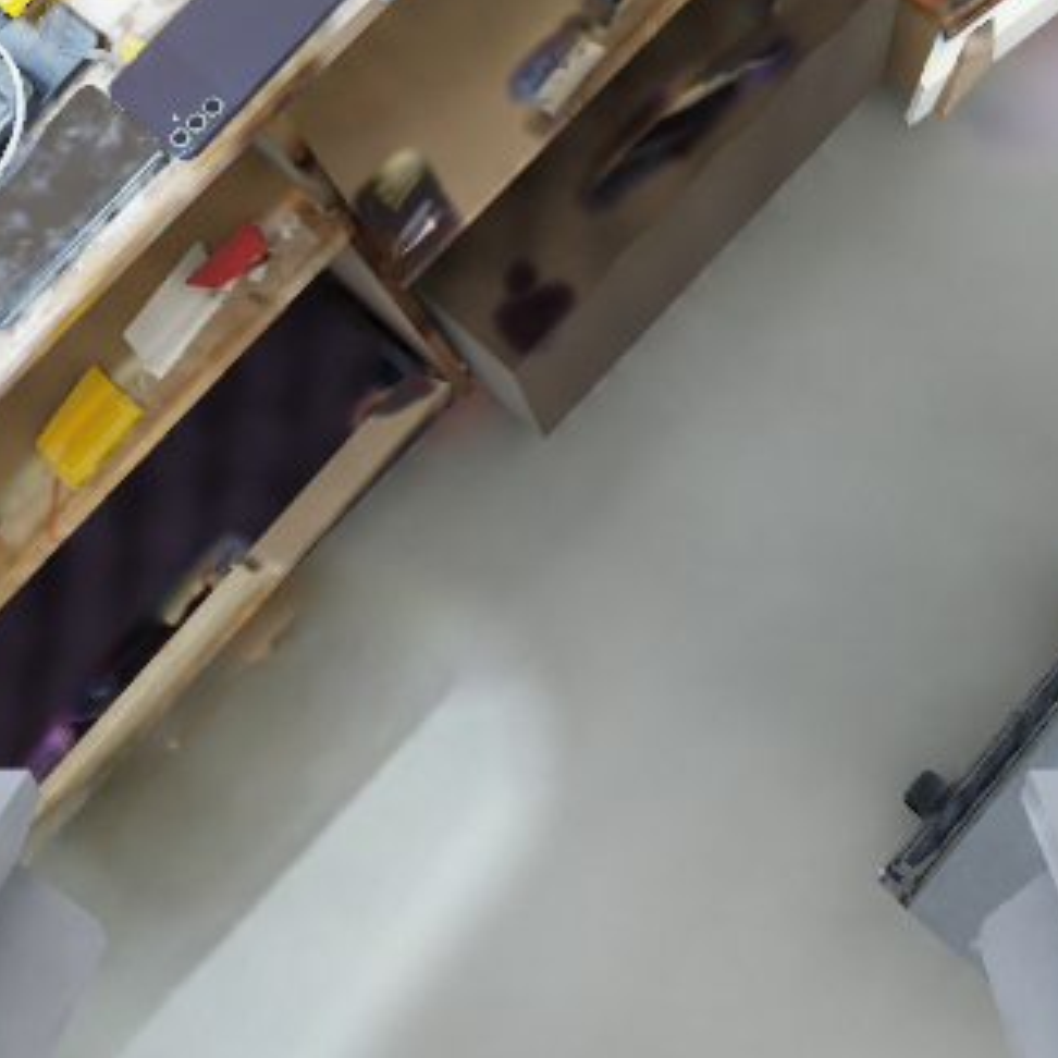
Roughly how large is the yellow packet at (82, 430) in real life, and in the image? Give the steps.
True size: about 7.9 cm
Opposite edges: (52, 465), (120, 387)
Size in the image = sqrt((120 - 52)^2 + (465 - 387)^2) = 103 px
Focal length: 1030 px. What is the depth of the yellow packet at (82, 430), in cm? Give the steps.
Distance from the camera = focal length * true size / size in the image = 1030 * 7.9 / 103 = 79.0 cm
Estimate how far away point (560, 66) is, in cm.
95.9
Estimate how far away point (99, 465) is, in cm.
80.0
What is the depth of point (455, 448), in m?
1.357
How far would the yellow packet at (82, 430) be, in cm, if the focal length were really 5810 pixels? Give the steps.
Distance from the camera = focal length * true size / size in the image = 5810 * 7.9 / 103 = 445.6 cm
